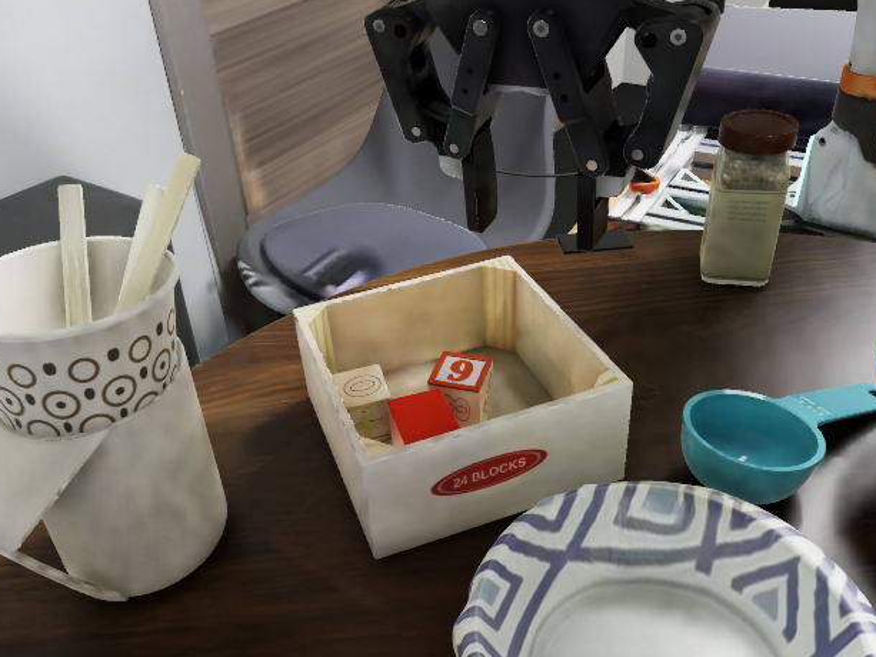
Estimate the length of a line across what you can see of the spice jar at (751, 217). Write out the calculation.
True span ≈ 4.6 cm
Edges: (706, 210), (781, 222)
Span in pixels = sqrt((781 - 706)^2 + (222 - 210)^2) = 76 px
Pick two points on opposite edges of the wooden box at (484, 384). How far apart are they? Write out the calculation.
True span ≈ 14.2 cm
Edges: (325, 437), (598, 348)
Span in pixels = sqrt((598 - 325)^2 + (437 - 348)^2) = 287 px
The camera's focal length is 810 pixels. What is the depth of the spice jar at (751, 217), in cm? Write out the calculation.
Depth = focal length * true span / span in pixels = 810 * 4.6 / 76 = 49.0 cm
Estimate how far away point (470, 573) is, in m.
0.37
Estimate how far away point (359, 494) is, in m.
0.37
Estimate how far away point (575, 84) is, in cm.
30.8
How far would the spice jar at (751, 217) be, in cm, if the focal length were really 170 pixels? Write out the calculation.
Depth = focal length * true span / span in pixels = 170 * 4.6 / 76 = 10.3 cm
